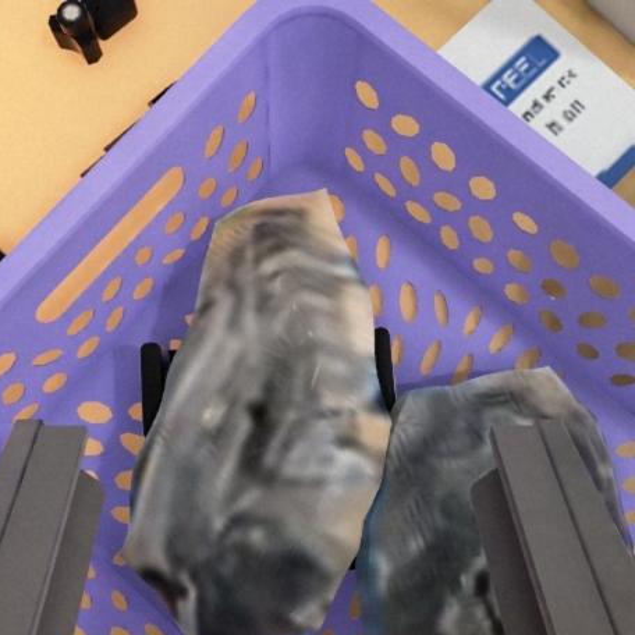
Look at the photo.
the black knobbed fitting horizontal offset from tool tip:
7.1 cm left
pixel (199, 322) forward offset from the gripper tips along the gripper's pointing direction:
6.5 cm
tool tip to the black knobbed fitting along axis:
15.9 cm
